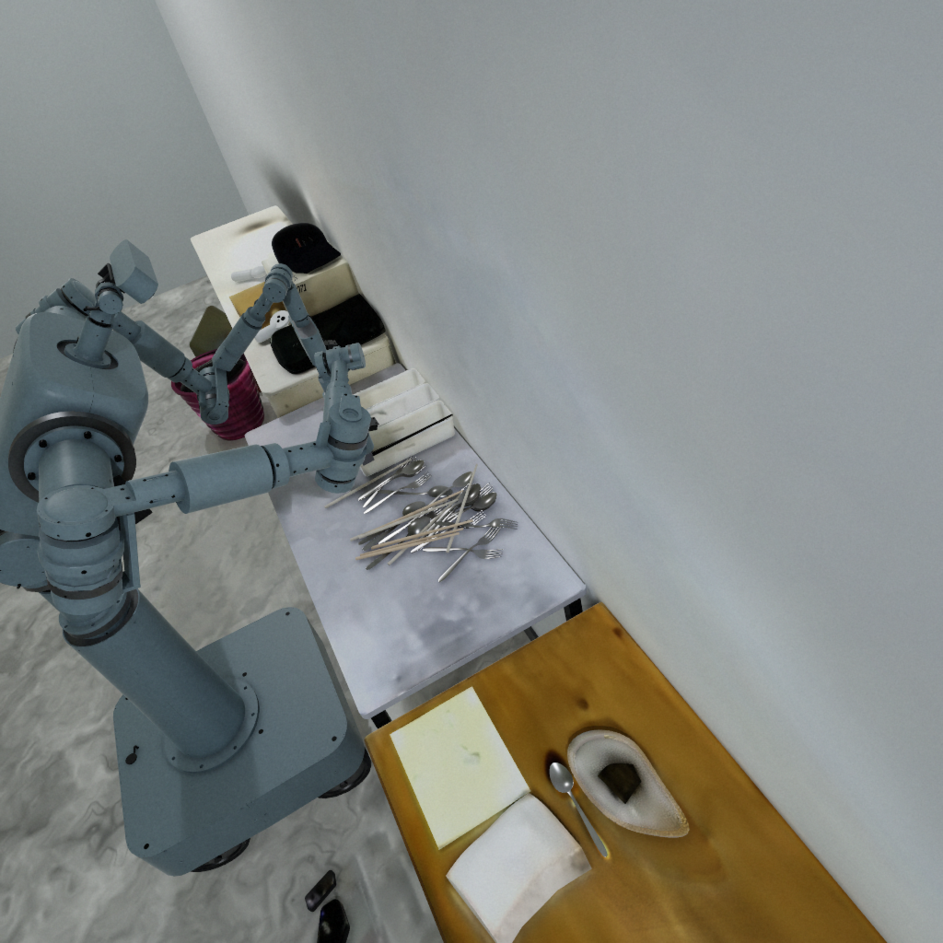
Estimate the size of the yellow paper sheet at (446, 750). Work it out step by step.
Physical span ≈ 20.9 cm
Opposite edges: (425, 713), (485, 820)
Apparent span = √((485 - 425)² + (820 - 713)²) = 123 px
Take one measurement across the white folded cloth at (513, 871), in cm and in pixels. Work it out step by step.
Physical span ≈ 17.3 cm
Opposite edges: (471, 910), (563, 826)
Apparent span = √((563 - 471)² + (910 - 826)²) = 125 px
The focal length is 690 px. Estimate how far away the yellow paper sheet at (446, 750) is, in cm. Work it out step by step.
Distance = focal length × physical span / apparent span = 690 × 20.9 / 123 = 117.2 cm
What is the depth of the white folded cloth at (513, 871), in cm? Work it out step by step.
Distance = focal length × physical span / apparent span = 690 × 17.3 / 125 = 95.5 cm
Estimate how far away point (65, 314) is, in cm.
133.8
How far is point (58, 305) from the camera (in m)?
1.386
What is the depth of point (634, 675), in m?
1.195
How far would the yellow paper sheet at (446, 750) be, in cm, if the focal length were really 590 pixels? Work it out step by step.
Distance = focal length × physical span / apparent span = 590 × 20.9 / 123 = 100.3 cm
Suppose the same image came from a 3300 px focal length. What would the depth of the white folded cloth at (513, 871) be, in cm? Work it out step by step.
Distance = focal length × physical span / apparent span = 3300 × 17.3 / 125 = 456.7 cm
